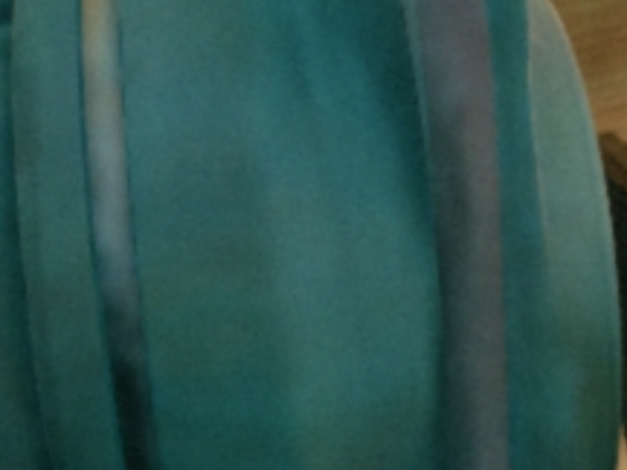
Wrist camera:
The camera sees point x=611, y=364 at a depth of 3.4 in.
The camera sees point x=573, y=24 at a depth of 5.7 in.
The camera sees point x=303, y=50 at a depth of 3.0 in.
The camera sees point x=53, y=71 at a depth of 2.9 in.
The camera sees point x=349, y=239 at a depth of 3.0 in.
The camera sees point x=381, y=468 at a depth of 3.1 in.
